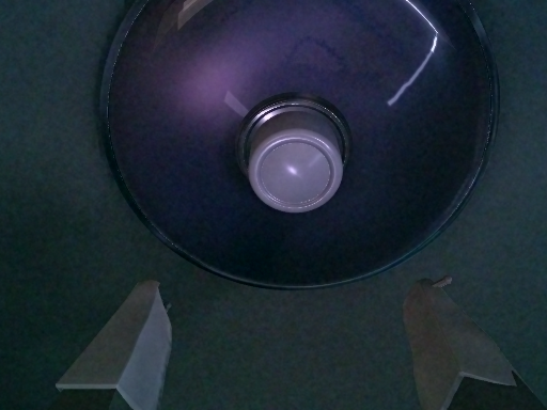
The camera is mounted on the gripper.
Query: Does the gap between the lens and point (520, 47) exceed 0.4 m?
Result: no
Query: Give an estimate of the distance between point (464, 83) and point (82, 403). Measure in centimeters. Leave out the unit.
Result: 12.2
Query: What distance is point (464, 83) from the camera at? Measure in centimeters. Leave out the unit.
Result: 14.8
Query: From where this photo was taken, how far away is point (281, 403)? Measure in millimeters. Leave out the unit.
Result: 238
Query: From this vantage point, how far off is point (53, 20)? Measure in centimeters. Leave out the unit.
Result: 15.3
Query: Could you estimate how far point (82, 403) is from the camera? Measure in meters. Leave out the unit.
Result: 0.091
